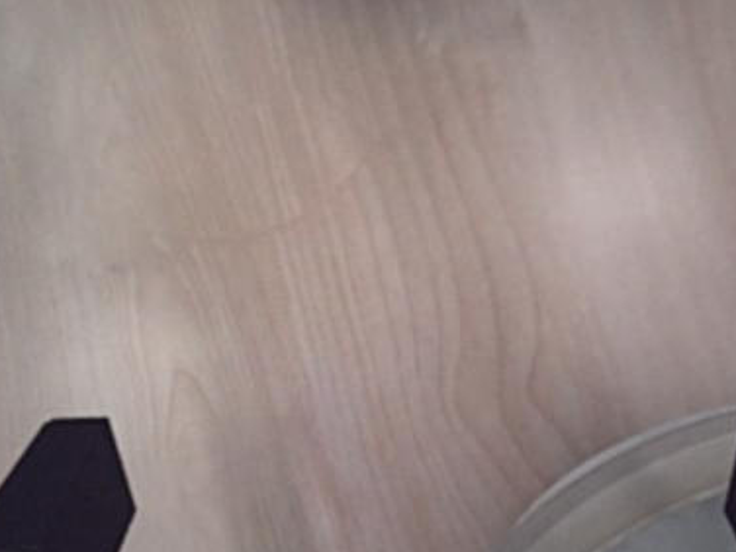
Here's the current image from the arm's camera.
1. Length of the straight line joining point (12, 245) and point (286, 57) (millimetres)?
Around 131mm
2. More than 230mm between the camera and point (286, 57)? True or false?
True
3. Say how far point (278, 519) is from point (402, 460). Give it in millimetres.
Around 48mm
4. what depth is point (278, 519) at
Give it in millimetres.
Around 264mm
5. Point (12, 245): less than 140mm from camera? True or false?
False
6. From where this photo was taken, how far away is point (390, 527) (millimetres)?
Around 254mm
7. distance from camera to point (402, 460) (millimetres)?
Around 257mm
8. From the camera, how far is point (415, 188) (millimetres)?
Around 275mm
